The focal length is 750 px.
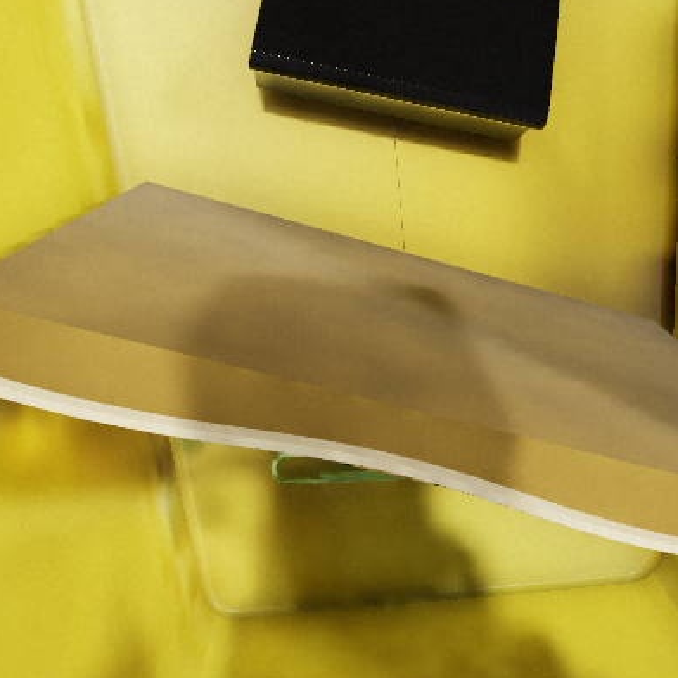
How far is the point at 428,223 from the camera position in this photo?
155mm

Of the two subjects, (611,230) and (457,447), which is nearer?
(457,447)

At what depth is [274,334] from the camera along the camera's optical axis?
88 mm

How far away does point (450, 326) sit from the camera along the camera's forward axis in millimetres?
112

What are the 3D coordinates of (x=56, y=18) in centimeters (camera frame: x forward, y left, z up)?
(12.9, 4.8, 5.5)

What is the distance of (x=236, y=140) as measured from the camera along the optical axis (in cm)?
14.9

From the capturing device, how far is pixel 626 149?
149 mm

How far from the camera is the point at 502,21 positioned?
0.426ft

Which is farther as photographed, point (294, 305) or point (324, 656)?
point (324, 656)

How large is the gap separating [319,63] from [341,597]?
125 mm

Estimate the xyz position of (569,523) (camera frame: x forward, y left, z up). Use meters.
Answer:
(0.082, -0.025, -0.020)

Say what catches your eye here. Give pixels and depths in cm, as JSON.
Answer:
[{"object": "brown divider", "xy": [165, 286], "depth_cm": 9.3}, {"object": "large black binder clip", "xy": [434, 31], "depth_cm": 12.8}, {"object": "green paper clip", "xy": [284, 481], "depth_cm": 17.2}]

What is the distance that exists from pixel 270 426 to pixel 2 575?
0.046m

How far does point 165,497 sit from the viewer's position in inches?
6.40

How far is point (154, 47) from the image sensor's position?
14.4cm

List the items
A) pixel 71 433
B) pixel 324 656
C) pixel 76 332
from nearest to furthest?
pixel 76 332
pixel 71 433
pixel 324 656

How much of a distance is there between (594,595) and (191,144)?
0.454ft

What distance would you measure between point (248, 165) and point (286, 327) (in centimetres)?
6.9
